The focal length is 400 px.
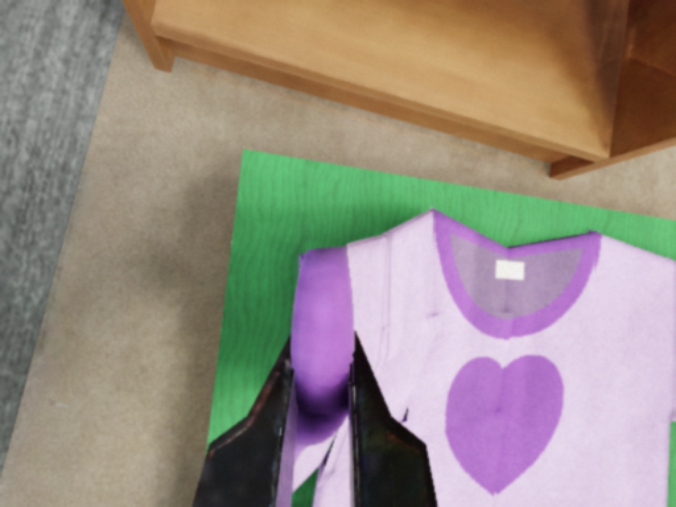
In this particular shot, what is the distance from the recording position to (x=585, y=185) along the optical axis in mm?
422

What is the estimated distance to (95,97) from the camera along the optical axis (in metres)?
0.338

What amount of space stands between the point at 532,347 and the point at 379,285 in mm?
191

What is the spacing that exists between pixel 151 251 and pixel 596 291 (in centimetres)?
35.4

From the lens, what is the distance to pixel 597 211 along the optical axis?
1.033 ft

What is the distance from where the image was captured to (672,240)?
33.0cm

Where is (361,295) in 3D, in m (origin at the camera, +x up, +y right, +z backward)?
(-0.014, 0.008, -0.138)

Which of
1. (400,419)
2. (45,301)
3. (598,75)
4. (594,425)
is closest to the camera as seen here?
(400,419)

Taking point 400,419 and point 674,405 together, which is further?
point 674,405

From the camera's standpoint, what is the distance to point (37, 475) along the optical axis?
0.996 ft

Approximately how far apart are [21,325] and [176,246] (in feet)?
0.442

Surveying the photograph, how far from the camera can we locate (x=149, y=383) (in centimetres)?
32.3

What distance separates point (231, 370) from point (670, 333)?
33.9 cm

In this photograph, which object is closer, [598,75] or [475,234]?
[475,234]

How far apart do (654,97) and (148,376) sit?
45.9 cm

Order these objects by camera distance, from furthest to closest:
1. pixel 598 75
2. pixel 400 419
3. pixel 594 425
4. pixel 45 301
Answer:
pixel 598 75 → pixel 45 301 → pixel 594 425 → pixel 400 419

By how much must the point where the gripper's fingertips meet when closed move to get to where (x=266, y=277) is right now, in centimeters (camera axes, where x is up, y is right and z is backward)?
(0.4, -4.3, -15.8)

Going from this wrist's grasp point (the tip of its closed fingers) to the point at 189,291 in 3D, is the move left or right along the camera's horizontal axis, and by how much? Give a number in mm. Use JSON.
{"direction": "left", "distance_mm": 121}

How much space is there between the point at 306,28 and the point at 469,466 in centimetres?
33.1

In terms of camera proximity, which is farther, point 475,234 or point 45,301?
point 45,301

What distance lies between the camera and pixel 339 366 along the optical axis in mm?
79

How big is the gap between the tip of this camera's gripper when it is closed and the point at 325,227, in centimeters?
17.2

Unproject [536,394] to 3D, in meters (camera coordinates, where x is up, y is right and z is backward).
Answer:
(-0.102, 0.145, -0.290)

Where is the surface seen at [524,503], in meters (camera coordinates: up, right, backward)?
(-0.179, 0.133, -0.285)

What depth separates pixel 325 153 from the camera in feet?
1.191

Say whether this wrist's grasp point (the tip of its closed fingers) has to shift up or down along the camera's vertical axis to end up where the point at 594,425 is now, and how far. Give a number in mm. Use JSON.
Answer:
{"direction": "down", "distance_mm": 110}

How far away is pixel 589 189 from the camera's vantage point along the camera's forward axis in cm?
42.3
